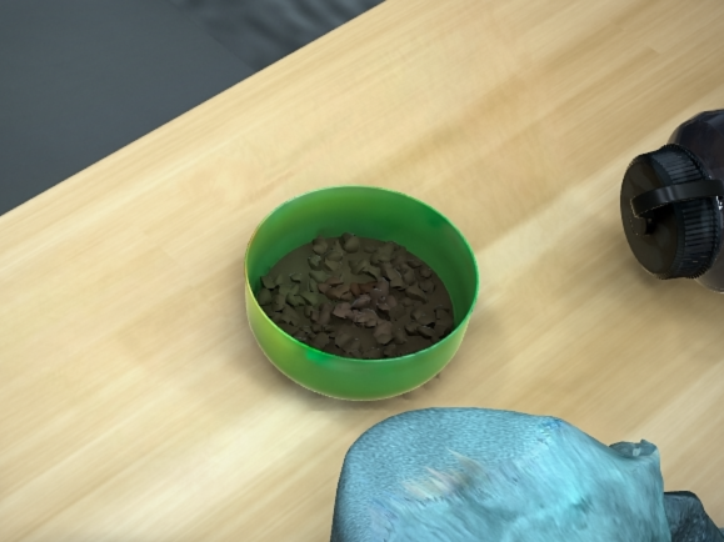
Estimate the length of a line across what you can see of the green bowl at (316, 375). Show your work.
Real span ≈ 12.2 cm
Opposite edges: (245, 292), (477, 292)
Span in the image = 477 - 245 = 232 px
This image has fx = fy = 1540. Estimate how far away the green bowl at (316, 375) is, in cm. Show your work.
Depth = focal length × real span / span in the image = 1540 × 12.2 / 232 = 81.0 cm
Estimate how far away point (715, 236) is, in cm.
78.7
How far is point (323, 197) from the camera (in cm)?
82.1
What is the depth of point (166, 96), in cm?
233.6
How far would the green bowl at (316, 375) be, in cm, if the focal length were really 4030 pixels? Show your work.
Depth = focal length × real span / span in the image = 4030 × 12.2 / 232 = 211.9 cm
